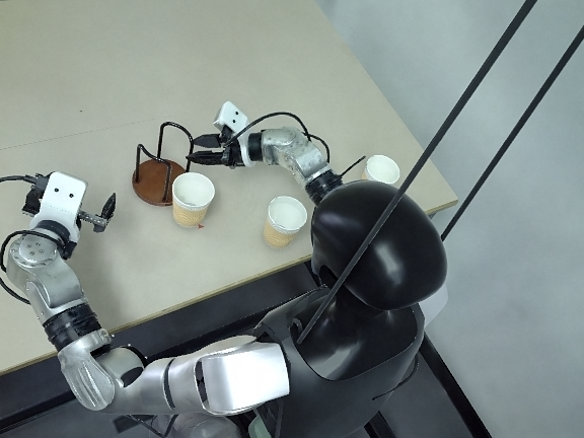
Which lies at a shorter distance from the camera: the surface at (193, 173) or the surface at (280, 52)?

the surface at (193, 173)

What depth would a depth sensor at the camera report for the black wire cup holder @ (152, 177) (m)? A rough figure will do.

about 1.09 m

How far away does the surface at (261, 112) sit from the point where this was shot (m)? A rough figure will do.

about 1.27 m

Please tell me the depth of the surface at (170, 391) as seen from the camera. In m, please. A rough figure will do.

about 0.66 m

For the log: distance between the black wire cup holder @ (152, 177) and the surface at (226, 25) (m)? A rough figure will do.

about 0.50 m

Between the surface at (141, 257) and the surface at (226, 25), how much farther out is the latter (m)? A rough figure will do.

about 0.39 m

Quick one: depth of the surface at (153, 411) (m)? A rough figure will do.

about 0.68 m

